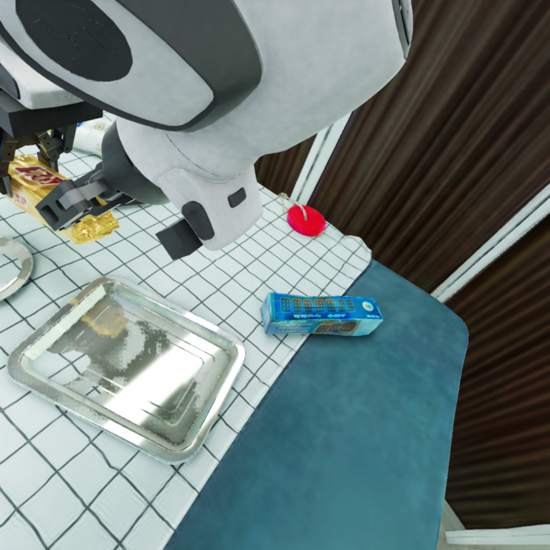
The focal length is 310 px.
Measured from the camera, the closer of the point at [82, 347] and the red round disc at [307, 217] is the point at [82, 347].
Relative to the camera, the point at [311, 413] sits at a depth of 43.6 cm.
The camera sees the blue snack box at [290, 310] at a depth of 48.0 cm.
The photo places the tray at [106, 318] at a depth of 43.0 cm.
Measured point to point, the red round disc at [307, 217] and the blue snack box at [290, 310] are 28.9 cm apart.
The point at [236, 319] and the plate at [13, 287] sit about 30.7 cm from each other.
